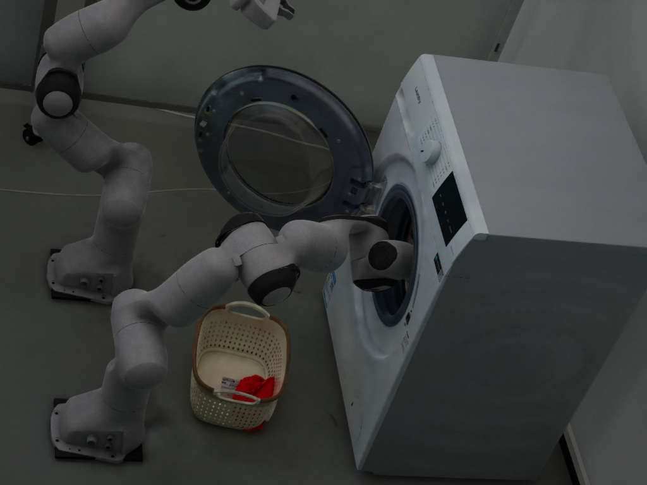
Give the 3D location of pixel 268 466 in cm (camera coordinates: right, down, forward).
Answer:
(-13.3, 53.9, 350.3)

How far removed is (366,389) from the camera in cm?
349.1

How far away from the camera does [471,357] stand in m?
3.28

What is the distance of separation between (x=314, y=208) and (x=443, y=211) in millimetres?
582

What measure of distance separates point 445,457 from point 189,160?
1.23 metres

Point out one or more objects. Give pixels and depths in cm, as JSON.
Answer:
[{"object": "beige laundry basket", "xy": [219, 383], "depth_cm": 363.6}]

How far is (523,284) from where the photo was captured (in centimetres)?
312.3

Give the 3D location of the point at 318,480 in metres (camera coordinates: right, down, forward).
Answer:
(-0.013, 0.575, 3.512)

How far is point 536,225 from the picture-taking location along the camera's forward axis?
3.05 m

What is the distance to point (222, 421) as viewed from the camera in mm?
3521

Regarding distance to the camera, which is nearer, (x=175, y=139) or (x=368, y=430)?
(x=368, y=430)

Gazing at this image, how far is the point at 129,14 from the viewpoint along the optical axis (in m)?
3.32

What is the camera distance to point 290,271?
3113mm

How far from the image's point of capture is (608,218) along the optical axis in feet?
10.28

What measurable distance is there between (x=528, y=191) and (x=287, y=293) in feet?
1.85

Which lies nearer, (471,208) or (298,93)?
(471,208)

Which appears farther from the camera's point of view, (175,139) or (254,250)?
(175,139)

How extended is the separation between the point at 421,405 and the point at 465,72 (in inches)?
30.66
